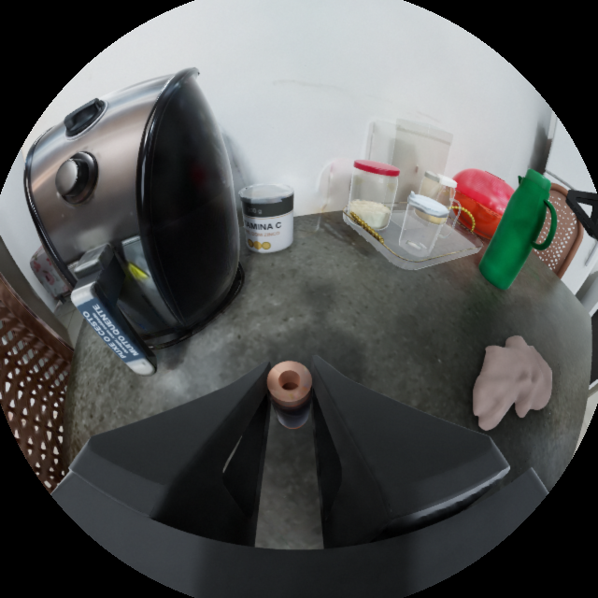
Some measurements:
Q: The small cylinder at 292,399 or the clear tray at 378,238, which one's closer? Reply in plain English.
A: That would be the small cylinder.
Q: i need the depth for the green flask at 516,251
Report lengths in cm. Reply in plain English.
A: 26.8 cm or so.
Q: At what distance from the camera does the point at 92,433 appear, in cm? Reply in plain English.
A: Its depth is about 14.3 cm.
